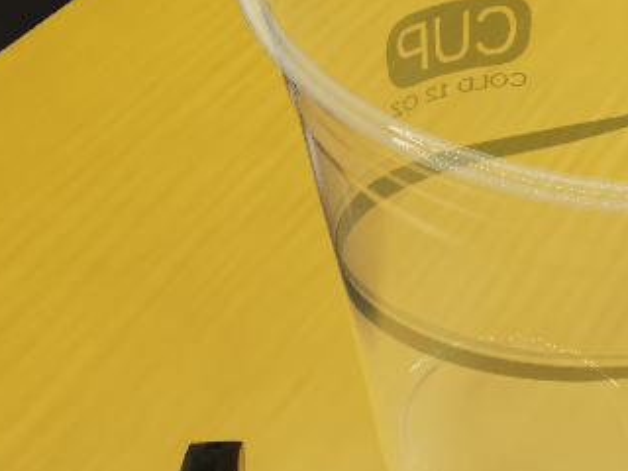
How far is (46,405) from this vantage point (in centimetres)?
23.4

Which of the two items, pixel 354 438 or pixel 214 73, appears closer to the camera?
pixel 354 438

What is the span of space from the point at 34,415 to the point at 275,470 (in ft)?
0.16

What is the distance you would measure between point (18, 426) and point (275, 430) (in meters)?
0.05

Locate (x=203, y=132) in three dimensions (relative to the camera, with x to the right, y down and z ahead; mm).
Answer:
(-27, -25, 291)

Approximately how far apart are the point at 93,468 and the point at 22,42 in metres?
0.14

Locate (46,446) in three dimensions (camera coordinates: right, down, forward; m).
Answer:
(-0.051, 0.040, 0.227)

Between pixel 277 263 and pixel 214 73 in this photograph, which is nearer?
pixel 277 263

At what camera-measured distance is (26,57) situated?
1.025 feet

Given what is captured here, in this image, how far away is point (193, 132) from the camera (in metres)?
0.29

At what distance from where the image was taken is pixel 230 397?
0.23 meters

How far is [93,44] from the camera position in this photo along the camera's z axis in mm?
317

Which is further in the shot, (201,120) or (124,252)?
(201,120)

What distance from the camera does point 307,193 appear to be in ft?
0.90

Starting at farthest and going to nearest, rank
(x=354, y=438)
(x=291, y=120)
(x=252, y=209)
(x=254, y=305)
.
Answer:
1. (x=291, y=120)
2. (x=252, y=209)
3. (x=254, y=305)
4. (x=354, y=438)

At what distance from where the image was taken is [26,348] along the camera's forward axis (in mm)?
244

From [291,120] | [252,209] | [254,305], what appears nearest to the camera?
[254,305]

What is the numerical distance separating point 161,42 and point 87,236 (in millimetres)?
74

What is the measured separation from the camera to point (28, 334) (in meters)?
0.25

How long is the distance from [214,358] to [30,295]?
0.144 ft

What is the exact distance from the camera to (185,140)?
289 millimetres

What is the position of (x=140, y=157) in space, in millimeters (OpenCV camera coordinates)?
(-42, -19, 284)

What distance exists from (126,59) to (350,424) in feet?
0.42
